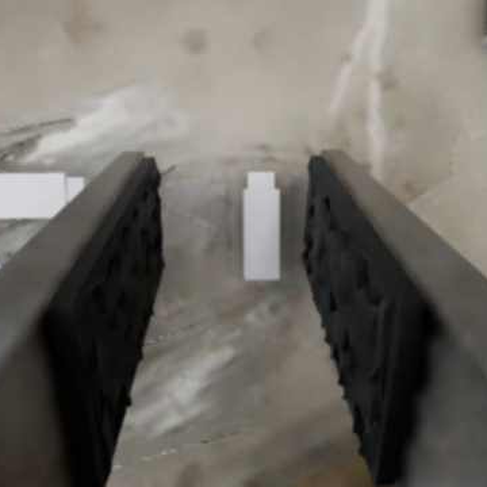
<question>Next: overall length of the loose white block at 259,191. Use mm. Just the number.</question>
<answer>22</answer>
